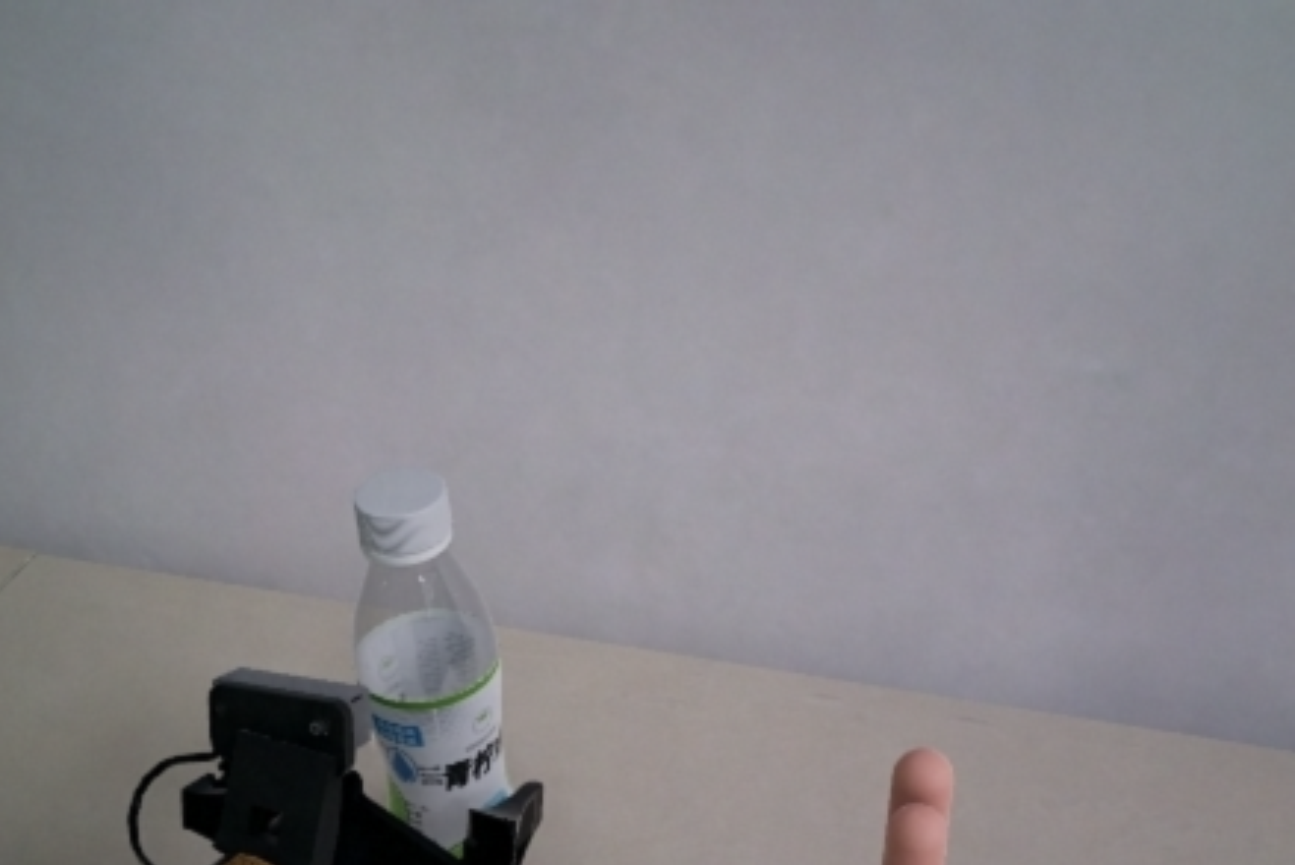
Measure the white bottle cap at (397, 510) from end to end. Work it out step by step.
Real span ≈ 4.1 cm
Edges: (354, 510), (450, 510)
Span in the image = 450 - 354 = 96 px
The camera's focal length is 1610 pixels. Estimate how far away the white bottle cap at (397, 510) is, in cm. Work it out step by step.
Depth = focal length · real span / span in the image = 1610 · 4.1 / 96 = 68.8 cm
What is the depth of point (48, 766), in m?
0.913
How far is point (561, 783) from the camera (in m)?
0.864
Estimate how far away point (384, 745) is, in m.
0.748
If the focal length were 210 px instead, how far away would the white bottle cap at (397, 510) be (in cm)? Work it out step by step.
Depth = focal length · real span / span in the image = 210 · 4.1 / 96 = 9.0 cm
